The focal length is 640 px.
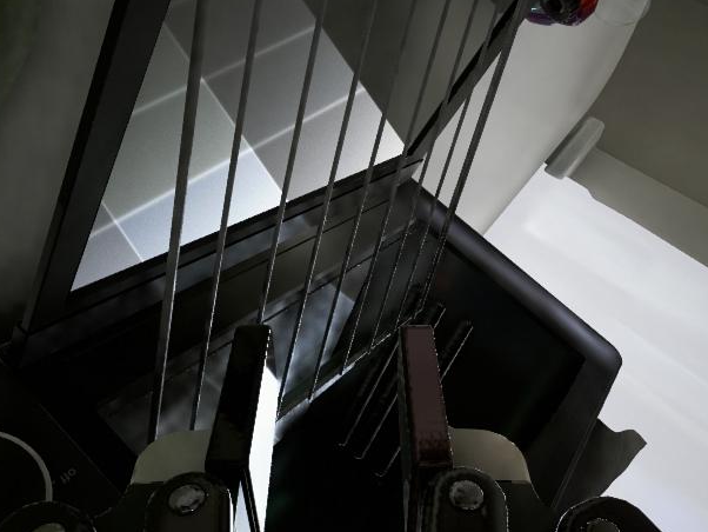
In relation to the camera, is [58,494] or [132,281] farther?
[132,281]

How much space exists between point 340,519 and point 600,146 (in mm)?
900

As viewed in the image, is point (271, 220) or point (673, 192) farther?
point (673, 192)

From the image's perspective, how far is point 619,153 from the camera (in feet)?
3.691

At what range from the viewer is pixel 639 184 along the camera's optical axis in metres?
1.042

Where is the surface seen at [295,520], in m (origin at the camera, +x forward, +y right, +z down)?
(0.446, -0.041, 0.178)

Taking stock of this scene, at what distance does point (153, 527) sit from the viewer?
0.088 m

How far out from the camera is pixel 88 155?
159mm

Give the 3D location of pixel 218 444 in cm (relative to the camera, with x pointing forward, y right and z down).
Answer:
(10.3, -2.2, 2.9)

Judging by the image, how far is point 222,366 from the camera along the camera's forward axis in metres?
0.321

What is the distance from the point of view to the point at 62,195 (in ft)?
0.544

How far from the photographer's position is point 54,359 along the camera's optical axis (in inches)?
8.64

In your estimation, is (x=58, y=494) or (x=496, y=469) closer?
(x=496, y=469)

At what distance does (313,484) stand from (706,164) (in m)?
0.972

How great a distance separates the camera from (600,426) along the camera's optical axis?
34.0cm

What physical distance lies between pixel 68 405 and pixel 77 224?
68mm

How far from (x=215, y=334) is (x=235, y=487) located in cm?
16.4
